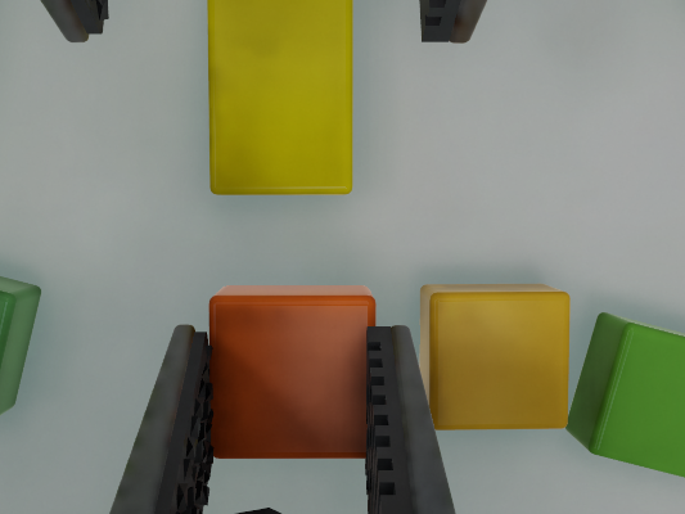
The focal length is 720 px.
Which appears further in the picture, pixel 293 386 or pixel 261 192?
pixel 261 192

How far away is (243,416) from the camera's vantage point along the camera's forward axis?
12.4 centimetres

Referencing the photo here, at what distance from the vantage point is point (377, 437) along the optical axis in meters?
0.103

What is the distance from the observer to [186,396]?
0.109 meters

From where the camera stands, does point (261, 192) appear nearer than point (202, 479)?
No

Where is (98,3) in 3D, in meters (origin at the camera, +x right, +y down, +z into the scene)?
(-0.035, -0.037, 0.103)

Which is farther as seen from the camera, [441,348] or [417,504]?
[441,348]

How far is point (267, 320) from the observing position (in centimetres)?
12.2

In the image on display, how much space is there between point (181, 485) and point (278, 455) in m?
0.029

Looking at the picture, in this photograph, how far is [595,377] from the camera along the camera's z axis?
15.7cm

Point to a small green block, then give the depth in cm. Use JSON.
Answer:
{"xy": [670, 387], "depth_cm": 15.1}

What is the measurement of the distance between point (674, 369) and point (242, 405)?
0.090 m

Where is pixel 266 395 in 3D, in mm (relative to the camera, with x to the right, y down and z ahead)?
(-13, 24, 123)

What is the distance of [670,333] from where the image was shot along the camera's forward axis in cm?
15.1

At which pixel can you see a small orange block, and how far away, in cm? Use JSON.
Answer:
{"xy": [260, 386], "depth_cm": 12.3}

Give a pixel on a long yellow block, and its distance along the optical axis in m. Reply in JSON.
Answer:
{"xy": [270, 70], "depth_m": 0.142}

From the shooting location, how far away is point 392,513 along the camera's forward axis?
9.2cm

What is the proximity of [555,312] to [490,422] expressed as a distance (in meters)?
0.026

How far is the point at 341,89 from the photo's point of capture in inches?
5.61

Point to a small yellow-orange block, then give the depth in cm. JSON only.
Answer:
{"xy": [517, 350], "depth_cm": 14.8}
